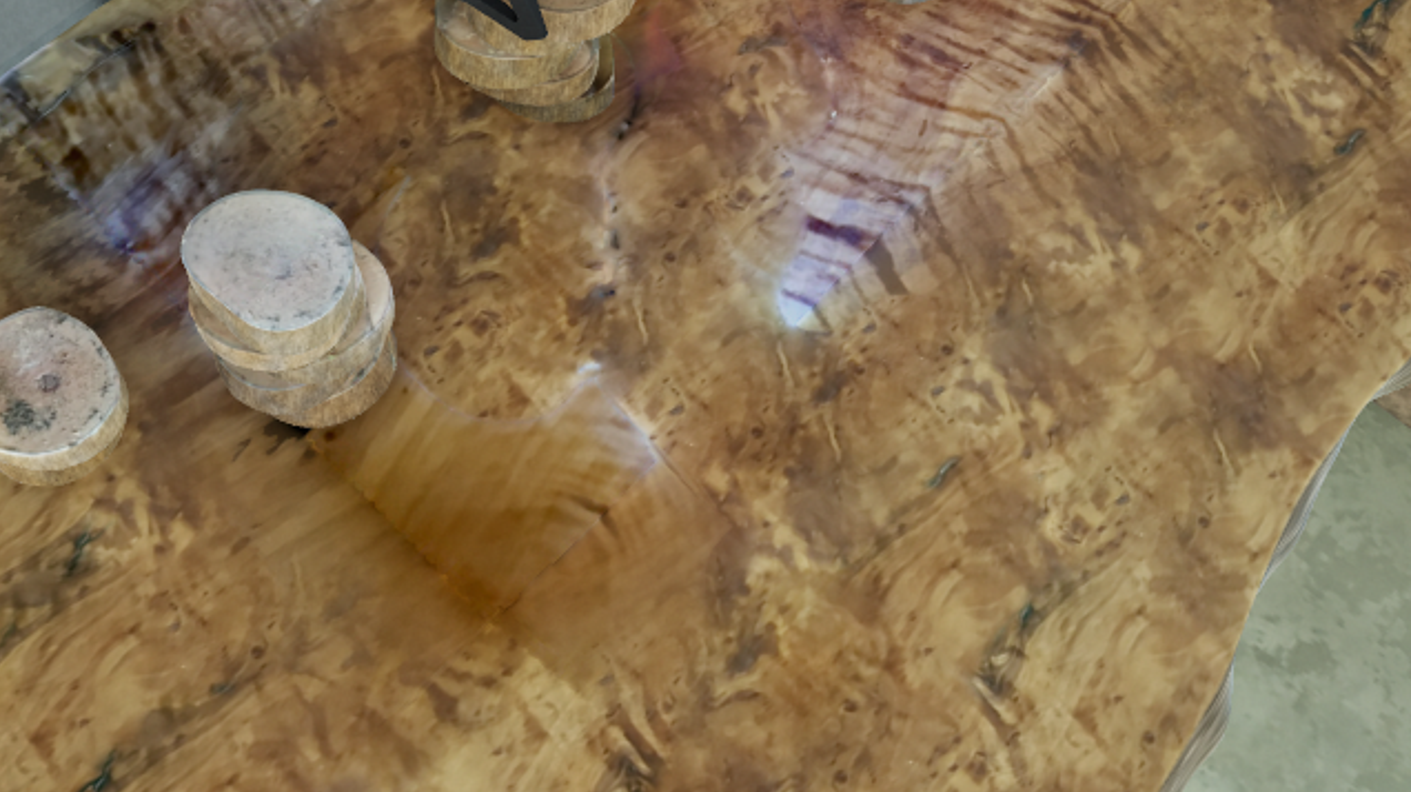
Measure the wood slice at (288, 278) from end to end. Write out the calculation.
True span ≈ 7.8 cm
Opposite edges: (212, 202), (339, 329)
Span in the image = √((339 − 212)² + (329 − 202)²) = 180 px
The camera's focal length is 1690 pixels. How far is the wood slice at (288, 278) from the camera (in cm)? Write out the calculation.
Distance = focal length × true span ÷ span in the image = 1690 × 7.8 ÷ 180 = 73.2 cm
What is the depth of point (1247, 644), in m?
1.72
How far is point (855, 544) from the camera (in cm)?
80.8
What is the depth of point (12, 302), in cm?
82.9
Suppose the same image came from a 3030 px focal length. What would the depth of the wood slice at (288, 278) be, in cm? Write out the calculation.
Distance = focal length × true span ÷ span in the image = 3030 × 7.8 ÷ 180 = 131.3 cm
